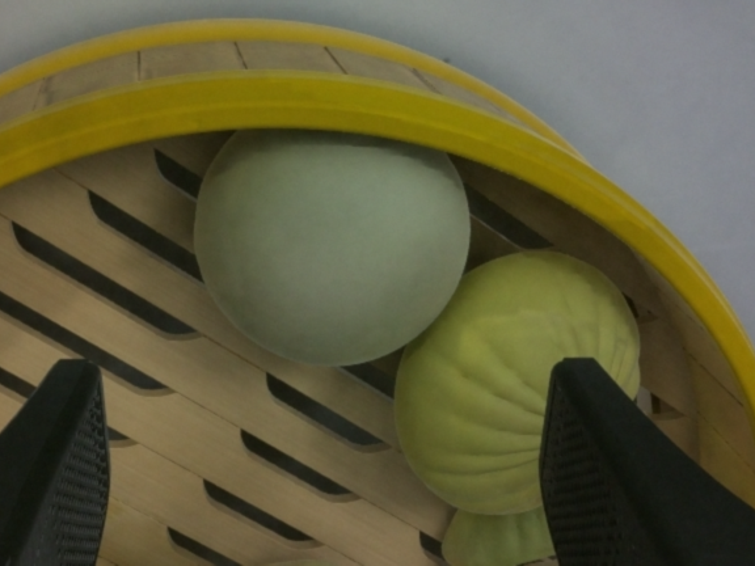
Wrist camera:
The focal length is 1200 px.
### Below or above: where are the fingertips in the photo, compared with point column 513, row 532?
In the photo, the fingertips are above point column 513, row 532.

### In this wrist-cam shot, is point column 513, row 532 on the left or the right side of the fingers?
For point column 513, row 532, it's right.

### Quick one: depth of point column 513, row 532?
I'd estimate 25.4 centimeters.

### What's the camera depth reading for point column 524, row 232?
Looks like 27.6 centimeters.

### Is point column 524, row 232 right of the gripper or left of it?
My answer: right.

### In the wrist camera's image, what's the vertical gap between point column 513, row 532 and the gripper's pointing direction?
Point column 513, row 532 is 6.9 centimeters down.

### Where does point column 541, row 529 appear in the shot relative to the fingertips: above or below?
Point column 541, row 529 appears below the fingertips in the shot.

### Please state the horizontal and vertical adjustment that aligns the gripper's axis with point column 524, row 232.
It's 4.9 centimeters right and 2.5 centimeters down in the gripper's frame.

